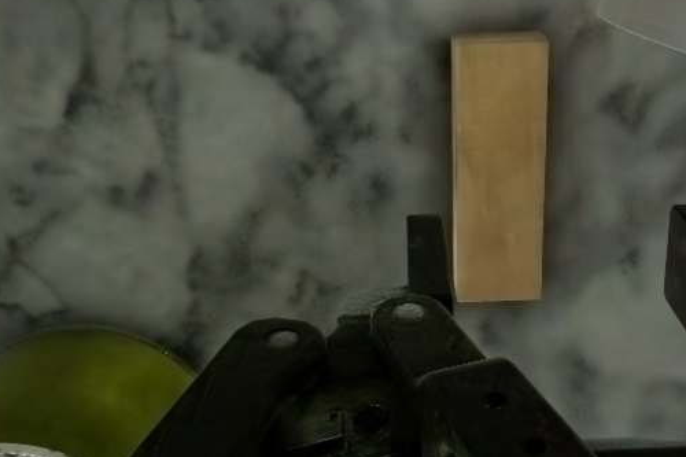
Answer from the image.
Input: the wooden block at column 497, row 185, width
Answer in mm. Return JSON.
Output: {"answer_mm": 25}
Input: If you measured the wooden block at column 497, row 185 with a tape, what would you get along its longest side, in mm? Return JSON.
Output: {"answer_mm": 77}
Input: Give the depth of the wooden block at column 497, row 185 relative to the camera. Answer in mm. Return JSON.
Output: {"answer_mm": 227}
